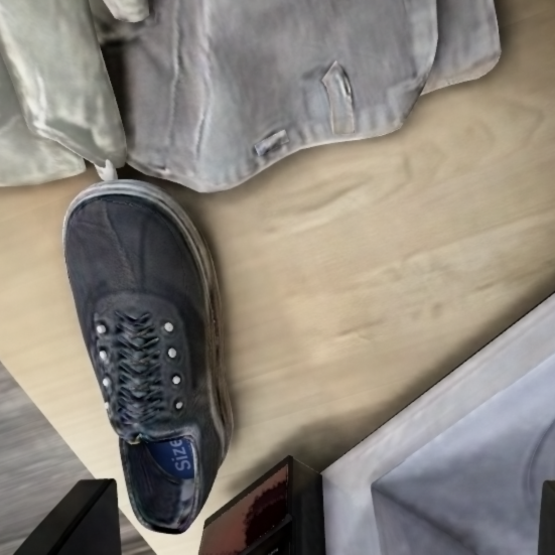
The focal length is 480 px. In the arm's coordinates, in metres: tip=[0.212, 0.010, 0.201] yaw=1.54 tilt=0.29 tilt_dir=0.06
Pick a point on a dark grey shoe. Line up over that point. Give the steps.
Dark grey shoe: at (156, 329)
Spot straight below the gripper: (311, 204)
Error right in the picture ≈ -0.088 m
Error up in the picture ≈ -0.055 m
Picture right, in the arm's axes = (cos(yaw), sin(yaw)) = (cos(1.54), sin(1.54)) = (0.031, 1.000)
Picture up, in the arm's axes = (-sin(yaw), cos(yaw)) = (-1.000, 0.031)
Move = error right * picture right + error up * picture up = -0.088 * (0.031, 1.000) + (-0.055) * (-1.000, 0.031) = (0.052, -0.090) m
Goal = tip + move = (0.212, 0.010) + (0.052, -0.090) = (0.264, -0.080) m
Length of the move = sqrt(0.052^2 + (-0.090)^2) = 0.104 m
Lined up already (within 0.02 m)? 0.104 >= 0.02, so no
